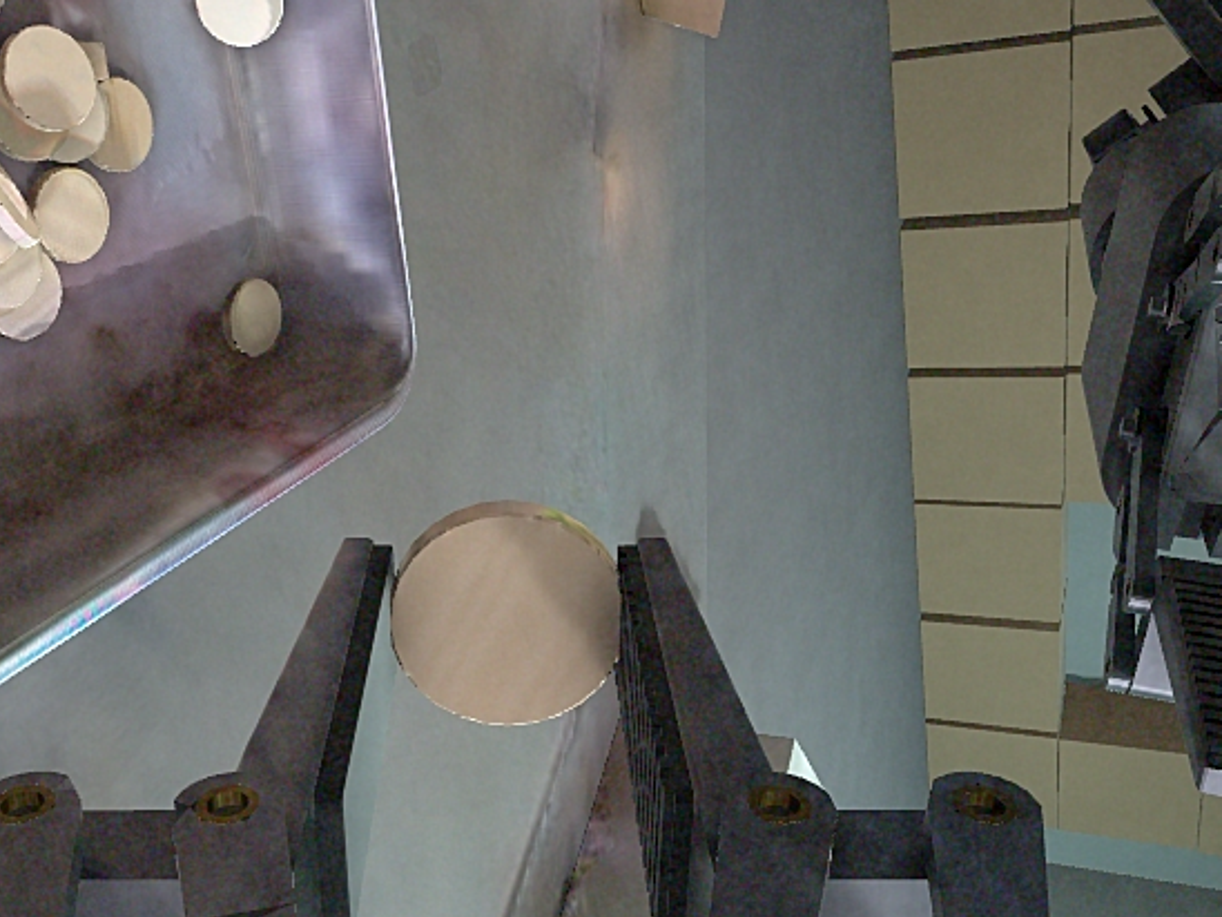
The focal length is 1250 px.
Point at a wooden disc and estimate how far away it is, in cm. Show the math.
Position in the image: (513, 592)
Endpoints: (390, 612), (619, 612)
Size in the image = 619 - 390 = 229 px
Physical size: about 3.3 cm
Depth = focal length * physical size / size in the image = 1250 * 3.3 / 229 = 18.0 cm
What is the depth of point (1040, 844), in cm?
11.2
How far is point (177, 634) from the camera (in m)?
1.357
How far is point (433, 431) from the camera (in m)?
1.818
